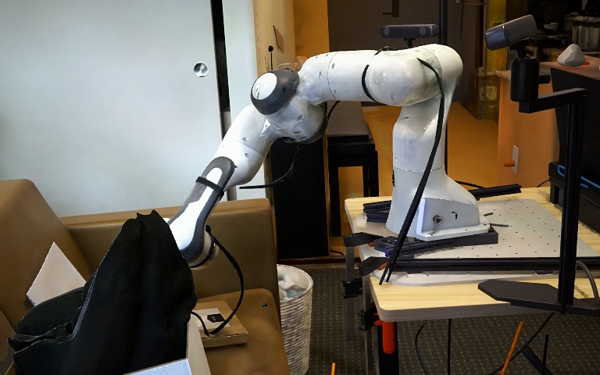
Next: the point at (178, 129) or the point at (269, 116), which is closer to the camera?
the point at (269, 116)

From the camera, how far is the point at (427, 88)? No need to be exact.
1.4 m

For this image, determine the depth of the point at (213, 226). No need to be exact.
2.0 m

